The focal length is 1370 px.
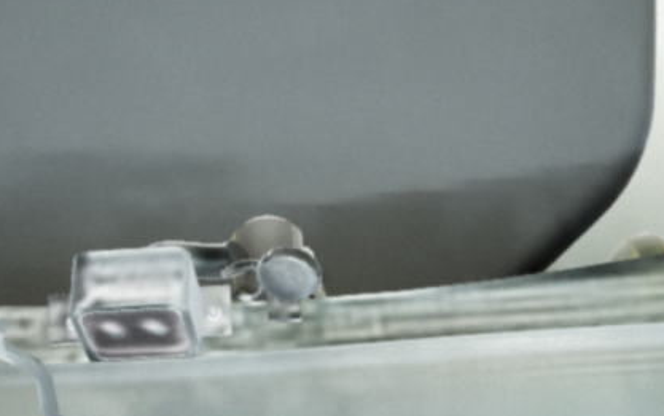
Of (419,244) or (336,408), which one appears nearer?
(336,408)

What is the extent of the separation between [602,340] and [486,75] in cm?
32.9

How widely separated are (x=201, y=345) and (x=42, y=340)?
7.0cm

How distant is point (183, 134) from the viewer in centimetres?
87.5

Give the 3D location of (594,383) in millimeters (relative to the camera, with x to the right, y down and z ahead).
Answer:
(115, 77, 596)

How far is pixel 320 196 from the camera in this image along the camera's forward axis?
2.832ft

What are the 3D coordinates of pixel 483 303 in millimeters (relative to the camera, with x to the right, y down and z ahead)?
(67, 43, 610)

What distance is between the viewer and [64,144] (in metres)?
0.872

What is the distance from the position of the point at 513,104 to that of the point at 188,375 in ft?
1.228

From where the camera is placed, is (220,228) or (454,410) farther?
(220,228)

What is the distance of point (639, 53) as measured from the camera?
2.984ft

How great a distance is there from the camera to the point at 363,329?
1.983 feet

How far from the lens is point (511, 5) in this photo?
917 mm

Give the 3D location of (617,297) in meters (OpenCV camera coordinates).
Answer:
(0.128, 0.040, 0.612)

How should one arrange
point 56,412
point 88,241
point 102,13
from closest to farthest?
point 56,412
point 88,241
point 102,13

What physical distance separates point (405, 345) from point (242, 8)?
37.7 centimetres

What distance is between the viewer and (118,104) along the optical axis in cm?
88.3

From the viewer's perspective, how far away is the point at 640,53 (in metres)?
0.910

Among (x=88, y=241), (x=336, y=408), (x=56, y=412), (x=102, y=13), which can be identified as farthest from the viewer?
(x=102, y=13)

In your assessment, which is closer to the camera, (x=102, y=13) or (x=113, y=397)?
(x=113, y=397)

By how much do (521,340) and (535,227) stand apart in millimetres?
271

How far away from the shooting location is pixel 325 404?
59.1 cm

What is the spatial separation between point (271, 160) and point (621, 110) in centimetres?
23.1
